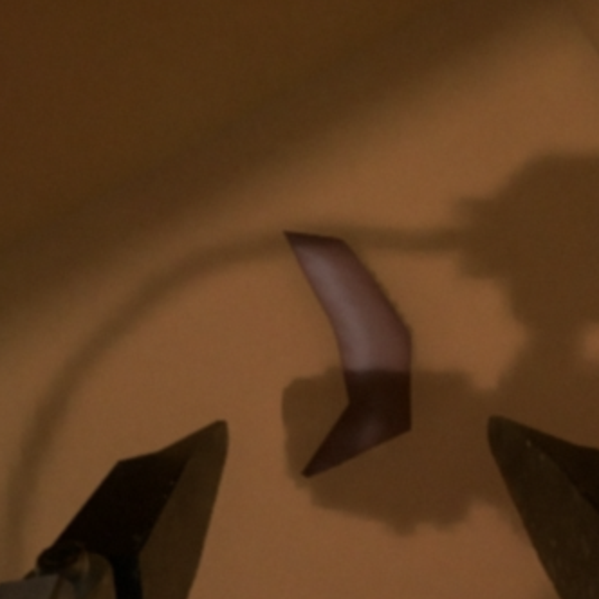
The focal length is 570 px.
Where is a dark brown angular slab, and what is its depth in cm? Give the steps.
Location: (372, 347)
Endpoints: (344, 240), (360, 454)
Span in the image = √((360 - 344)² + (454 - 240)²) = 215 px
Real span ≈ 5.8 cm
Distance from the camera = focal length · real span / span in the image = 570 · 5.8 / 215 = 15.4 cm
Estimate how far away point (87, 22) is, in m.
0.104
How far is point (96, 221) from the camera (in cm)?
16.6
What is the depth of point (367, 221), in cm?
16.2
